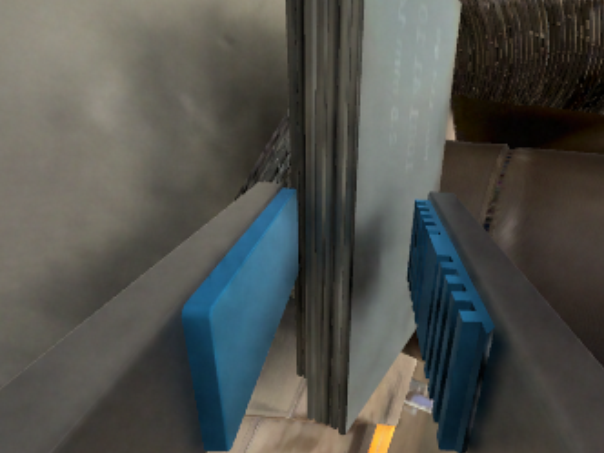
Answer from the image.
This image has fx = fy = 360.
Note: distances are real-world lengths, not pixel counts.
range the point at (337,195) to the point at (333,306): 2.6 cm.
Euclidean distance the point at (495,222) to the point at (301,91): 12.0 cm.
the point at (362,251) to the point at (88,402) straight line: 5.9 cm.
